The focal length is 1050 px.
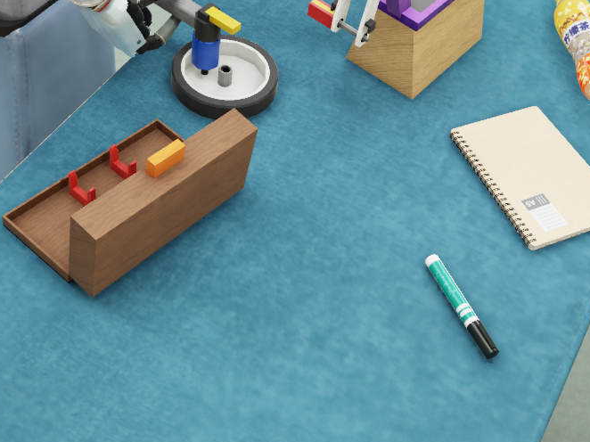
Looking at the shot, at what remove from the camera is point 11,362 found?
43.58 inches

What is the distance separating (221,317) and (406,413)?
0.230 meters

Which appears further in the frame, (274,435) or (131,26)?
(131,26)

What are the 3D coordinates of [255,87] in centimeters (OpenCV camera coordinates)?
(-5.3, -17.8, 140.3)

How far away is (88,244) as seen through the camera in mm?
1079

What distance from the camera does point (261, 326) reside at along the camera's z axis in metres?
1.169

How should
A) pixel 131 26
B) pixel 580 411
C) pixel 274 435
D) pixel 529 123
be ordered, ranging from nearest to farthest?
pixel 274 435
pixel 131 26
pixel 529 123
pixel 580 411

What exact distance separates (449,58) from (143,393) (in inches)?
26.34

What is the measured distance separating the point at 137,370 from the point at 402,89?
0.557 meters

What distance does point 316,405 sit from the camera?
3.656 feet

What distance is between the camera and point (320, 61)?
4.783 ft

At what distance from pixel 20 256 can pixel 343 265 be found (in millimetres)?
368

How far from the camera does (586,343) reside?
2.192 metres

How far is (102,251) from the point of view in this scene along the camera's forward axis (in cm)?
109.2

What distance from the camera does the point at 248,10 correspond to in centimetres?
150.9

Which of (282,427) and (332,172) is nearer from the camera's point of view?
(282,427)

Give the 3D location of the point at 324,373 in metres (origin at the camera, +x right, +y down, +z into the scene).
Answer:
(0.033, 0.166, 1.140)
